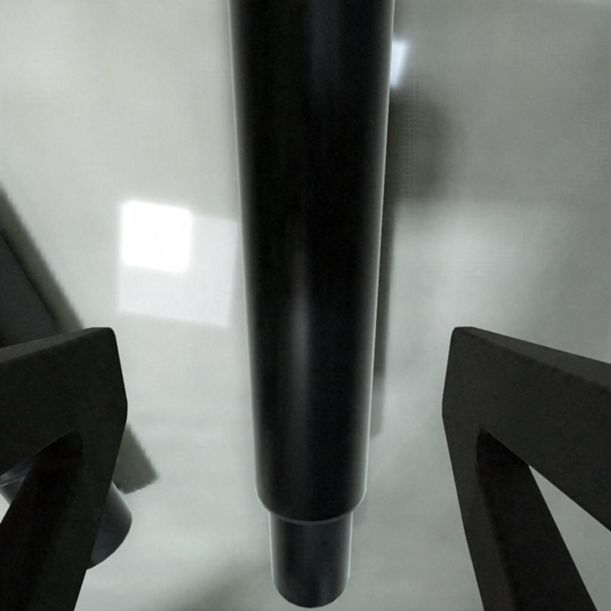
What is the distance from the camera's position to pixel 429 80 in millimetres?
109

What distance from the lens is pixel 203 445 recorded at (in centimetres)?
14.9

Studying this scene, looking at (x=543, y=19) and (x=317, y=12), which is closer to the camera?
(x=317, y=12)

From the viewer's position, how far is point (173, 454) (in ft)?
0.49

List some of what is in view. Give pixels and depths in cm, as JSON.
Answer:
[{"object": "black support pole", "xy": [320, 328], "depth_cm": 10.2}]

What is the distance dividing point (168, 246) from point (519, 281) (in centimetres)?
8.3

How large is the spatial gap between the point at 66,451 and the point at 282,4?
68 millimetres

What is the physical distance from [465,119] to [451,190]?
0.049 ft

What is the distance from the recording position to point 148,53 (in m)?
0.11

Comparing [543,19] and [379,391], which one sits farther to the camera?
[379,391]

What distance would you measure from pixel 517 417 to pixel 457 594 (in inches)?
5.99

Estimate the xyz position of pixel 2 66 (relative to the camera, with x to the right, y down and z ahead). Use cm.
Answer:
(-6.1, -4.8, 10.8)

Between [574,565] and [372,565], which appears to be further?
[372,565]

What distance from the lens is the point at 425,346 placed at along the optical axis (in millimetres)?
135

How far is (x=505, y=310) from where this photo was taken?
5.15 inches

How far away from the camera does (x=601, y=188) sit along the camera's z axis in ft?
0.39

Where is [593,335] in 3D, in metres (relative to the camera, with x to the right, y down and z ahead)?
(0.072, 0.007, 0.134)

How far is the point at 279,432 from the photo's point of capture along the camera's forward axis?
114 millimetres
